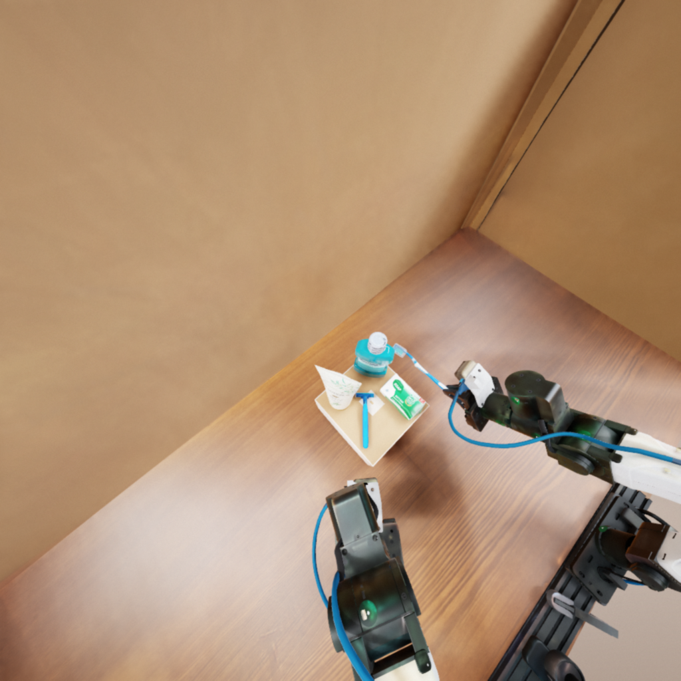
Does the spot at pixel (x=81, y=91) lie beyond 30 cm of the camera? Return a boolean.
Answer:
false
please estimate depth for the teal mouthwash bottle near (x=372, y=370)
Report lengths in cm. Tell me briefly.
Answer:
Maybe 54.4 cm.
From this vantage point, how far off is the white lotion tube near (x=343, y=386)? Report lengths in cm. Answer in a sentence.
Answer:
That's 39.6 cm.
